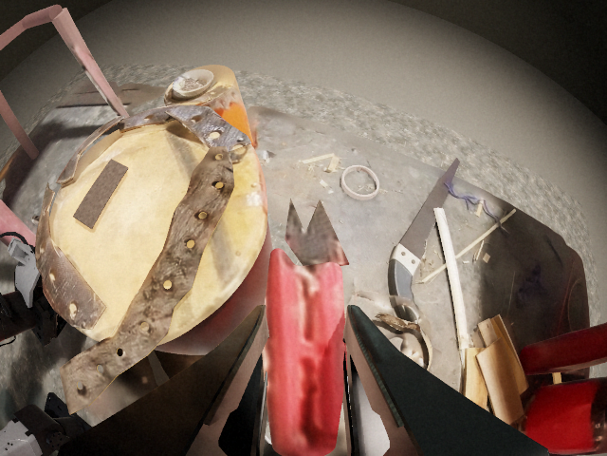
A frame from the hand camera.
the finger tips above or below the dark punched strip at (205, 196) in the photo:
below
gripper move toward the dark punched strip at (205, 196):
left: 6.5 cm, then up: 1.8 cm, then forward: 8.7 cm
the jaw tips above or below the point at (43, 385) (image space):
above
